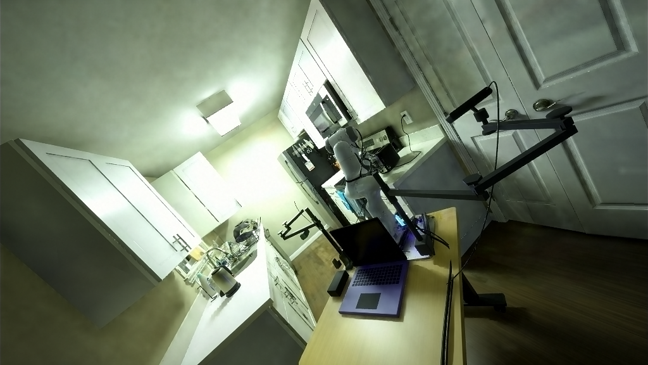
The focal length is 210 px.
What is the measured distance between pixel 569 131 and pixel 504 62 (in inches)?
34.70

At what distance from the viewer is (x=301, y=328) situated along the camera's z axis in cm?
147.3

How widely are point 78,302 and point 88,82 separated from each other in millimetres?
1105

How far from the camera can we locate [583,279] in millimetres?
1156

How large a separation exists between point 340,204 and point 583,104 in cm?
248.7

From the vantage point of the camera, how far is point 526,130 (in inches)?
47.71

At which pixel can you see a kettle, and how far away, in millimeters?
[224, 274], 1660 millimeters

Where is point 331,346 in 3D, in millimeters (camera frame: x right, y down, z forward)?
(32, 722, 907)

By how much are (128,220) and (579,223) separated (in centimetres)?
276.4

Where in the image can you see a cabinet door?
(59, 165)

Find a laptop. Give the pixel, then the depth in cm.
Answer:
[377, 261], 112.7 cm

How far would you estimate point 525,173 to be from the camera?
137.9 centimetres

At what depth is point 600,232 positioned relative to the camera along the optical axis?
4.090 feet

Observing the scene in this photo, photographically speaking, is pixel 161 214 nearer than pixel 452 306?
No

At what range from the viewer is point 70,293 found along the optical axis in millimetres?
983

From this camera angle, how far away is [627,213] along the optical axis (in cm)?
110.2

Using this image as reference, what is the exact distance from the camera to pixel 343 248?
1.195 m

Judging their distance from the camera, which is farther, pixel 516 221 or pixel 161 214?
pixel 516 221

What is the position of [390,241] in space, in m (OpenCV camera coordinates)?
(0.323, 0.286, 1.008)
